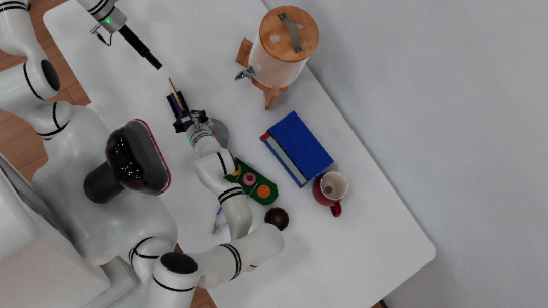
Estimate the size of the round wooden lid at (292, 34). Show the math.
Physical span ≈ 15.2 cm
Edge pixels: (259, 34), (318, 34)
Span in the image = 318 - 259 = 59 px
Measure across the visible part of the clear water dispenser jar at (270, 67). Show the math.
Physical span ≈ 14.0 cm
Edge pixels: (249, 56), (294, 79)
Span in the image = sqrt((294 - 249)^2 + (79 - 56)^2) = 51 px
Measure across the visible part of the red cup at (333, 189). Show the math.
Physical span ≈ 9.8 cm
Edge pixels: (321, 204), (344, 177)
Span in the image = sqrt((344 - 321)^2 + (204 - 177)^2) = 35 px
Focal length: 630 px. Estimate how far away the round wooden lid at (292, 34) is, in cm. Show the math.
Depth = focal length * physical span / span in the image = 630 * 15.2 / 59 = 162.3 cm
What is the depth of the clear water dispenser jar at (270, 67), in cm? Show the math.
Depth = focal length * physical span / span in the image = 630 * 14.0 / 51 = 172.9 cm
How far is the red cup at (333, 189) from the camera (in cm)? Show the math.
Depth = focal length * physical span / span in the image = 630 * 9.8 / 35 = 176.4 cm
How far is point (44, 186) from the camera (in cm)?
119.3
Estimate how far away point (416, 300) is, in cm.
211.8
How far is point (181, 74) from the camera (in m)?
1.839
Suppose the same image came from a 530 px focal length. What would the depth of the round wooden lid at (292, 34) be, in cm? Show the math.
Depth = focal length * physical span / span in the image = 530 * 15.2 / 59 = 136.5 cm
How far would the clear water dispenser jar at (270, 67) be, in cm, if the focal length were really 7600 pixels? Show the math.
Depth = focal length * physical span / span in the image = 7600 * 14.0 / 51 = 2086.3 cm
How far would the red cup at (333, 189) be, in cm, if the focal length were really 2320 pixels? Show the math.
Depth = focal length * physical span / span in the image = 2320 * 9.8 / 35 = 649.6 cm
